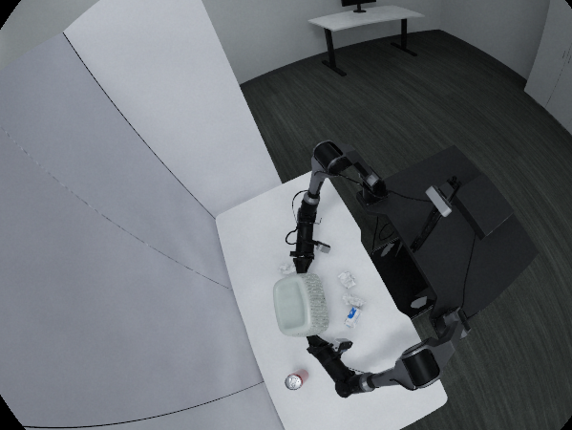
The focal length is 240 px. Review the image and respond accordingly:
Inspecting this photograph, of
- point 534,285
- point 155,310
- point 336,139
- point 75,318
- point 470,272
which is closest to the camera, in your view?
point 75,318

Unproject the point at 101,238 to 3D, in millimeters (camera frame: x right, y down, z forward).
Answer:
(-375, 48, 381)

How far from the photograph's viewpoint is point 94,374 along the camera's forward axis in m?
0.212

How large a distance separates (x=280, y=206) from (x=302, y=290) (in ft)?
1.654

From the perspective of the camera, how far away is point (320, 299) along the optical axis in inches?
27.67

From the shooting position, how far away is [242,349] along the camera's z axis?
0.745 m

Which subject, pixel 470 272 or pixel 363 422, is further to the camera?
pixel 470 272

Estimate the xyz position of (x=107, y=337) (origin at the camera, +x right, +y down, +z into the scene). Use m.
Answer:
(-0.298, 0.204, 0.280)

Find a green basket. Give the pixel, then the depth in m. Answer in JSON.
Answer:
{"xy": [291, 318], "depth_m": 0.674}

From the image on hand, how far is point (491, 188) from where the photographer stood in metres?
0.788

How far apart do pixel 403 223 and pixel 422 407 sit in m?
0.745

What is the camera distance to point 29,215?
21.4 centimetres

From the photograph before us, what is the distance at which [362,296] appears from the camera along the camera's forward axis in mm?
825

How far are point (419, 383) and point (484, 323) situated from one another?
1.418 meters

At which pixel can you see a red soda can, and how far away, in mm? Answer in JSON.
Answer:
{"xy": [299, 378], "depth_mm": 617}

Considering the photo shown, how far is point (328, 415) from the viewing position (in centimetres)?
63.4

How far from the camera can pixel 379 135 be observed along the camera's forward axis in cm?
213.8

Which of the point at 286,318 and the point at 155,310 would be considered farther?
the point at 286,318

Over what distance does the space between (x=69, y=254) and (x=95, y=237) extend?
0.290ft
